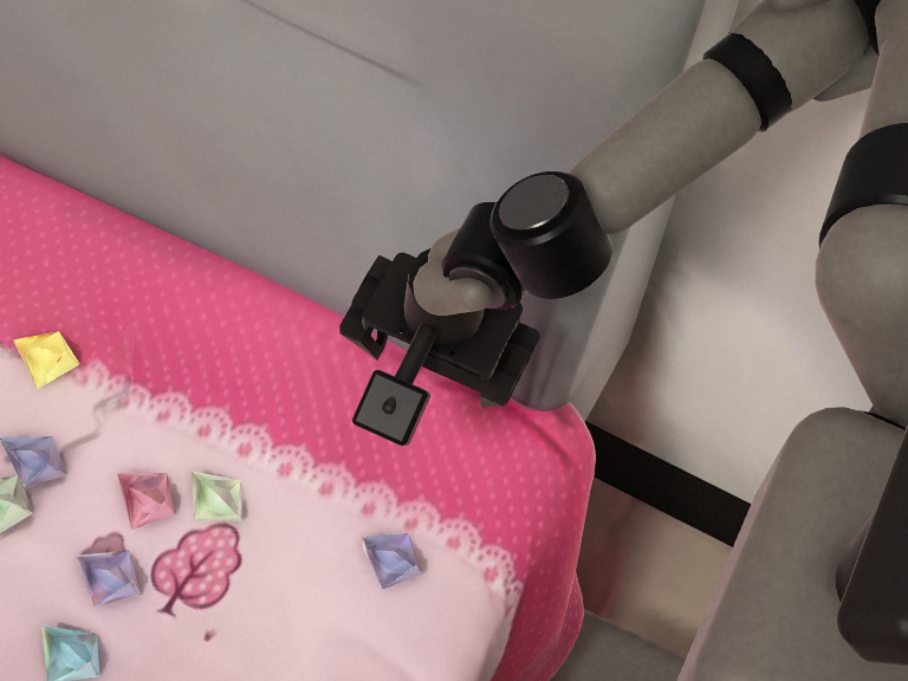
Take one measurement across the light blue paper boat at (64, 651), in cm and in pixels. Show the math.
Physical size ≈ 4.3 cm
Endpoints: (45, 653), (98, 650)
Apparent size = sqrt((98 - 45)^2 + (653 - 650)^2) = 53 px
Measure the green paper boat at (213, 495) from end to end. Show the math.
Physical size ≈ 4.2 cm
Endpoints: (192, 495), (242, 496)
Apparent size = sqrt((242 - 192)^2 + (496 - 495)^2) = 50 px
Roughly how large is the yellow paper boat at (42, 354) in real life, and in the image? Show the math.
Physical size ≈ 4.1 cm
Endpoints: (24, 364), (66, 342)
Apparent size = sqrt((66 - 24)^2 + (364 - 342)^2) = 47 px
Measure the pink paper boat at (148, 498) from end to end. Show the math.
Physical size ≈ 4.2 cm
Endpoints: (142, 473), (154, 521)
Apparent size = sqrt((154 - 142)^2 + (521 - 473)^2) = 49 px
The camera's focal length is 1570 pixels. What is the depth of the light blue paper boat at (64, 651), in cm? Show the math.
Depth = focal length * physical size / apparent size = 1570 * 4.3 / 53 = 127.4 cm
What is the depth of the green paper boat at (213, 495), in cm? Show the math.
Depth = focal length * physical size / apparent size = 1570 * 4.2 / 50 = 131.9 cm
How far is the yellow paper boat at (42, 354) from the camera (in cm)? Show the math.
Depth = focal length * physical size / apparent size = 1570 * 4.1 / 47 = 137.0 cm
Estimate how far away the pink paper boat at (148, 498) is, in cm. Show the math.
Depth = focal length * physical size / apparent size = 1570 * 4.2 / 49 = 134.6 cm
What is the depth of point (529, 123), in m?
1.144
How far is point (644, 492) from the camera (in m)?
1.863
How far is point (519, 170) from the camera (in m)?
1.178
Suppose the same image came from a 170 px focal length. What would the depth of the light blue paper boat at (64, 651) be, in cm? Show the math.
Depth = focal length * physical size / apparent size = 170 * 4.3 / 53 = 13.8 cm
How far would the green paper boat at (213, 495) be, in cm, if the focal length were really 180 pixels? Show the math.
Depth = focal length * physical size / apparent size = 180 * 4.2 / 50 = 15.1 cm
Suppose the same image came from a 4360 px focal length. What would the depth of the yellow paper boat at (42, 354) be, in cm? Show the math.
Depth = focal length * physical size / apparent size = 4360 * 4.1 / 47 = 380.3 cm
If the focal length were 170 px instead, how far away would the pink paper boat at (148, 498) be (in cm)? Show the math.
Depth = focal length * physical size / apparent size = 170 * 4.2 / 49 = 14.6 cm
